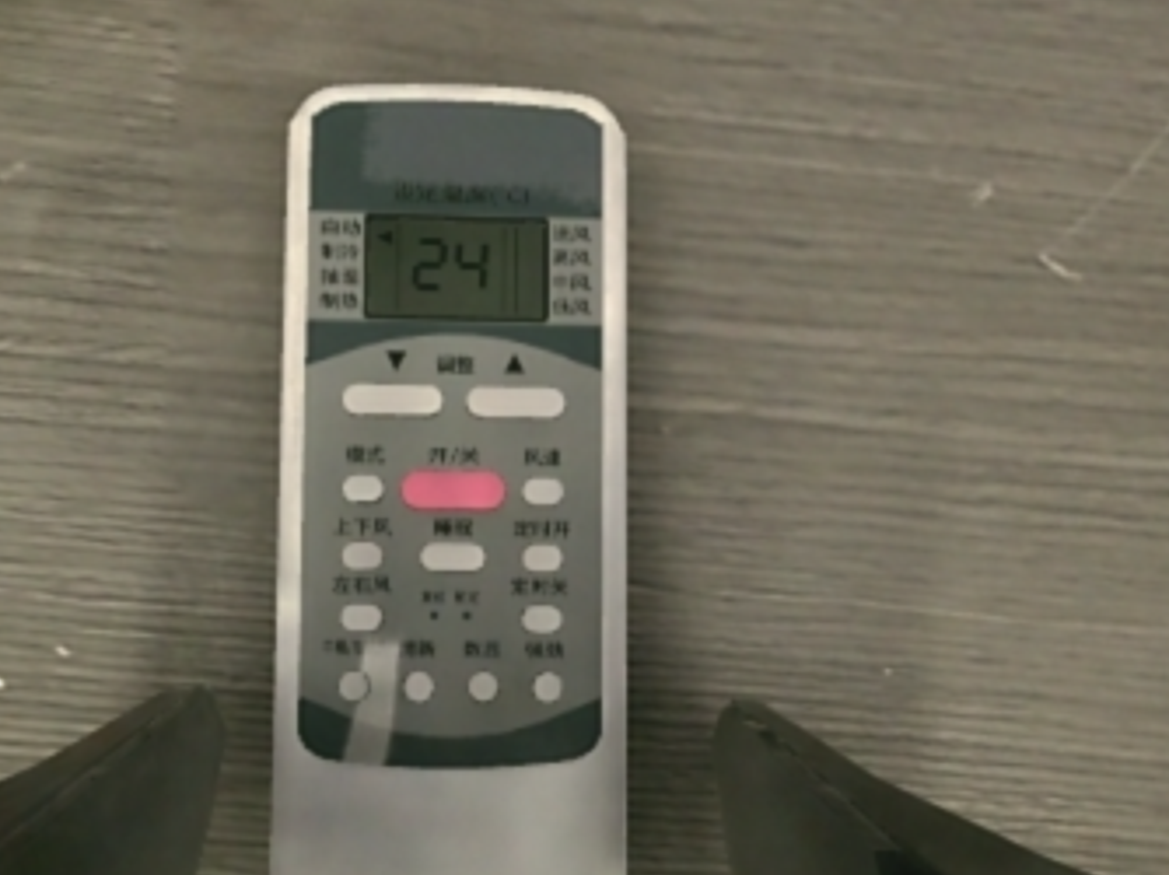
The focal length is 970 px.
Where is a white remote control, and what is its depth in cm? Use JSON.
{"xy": [491, 596], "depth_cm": 14.7}
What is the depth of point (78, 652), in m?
0.161
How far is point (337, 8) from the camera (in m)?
0.169
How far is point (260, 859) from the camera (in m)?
0.160
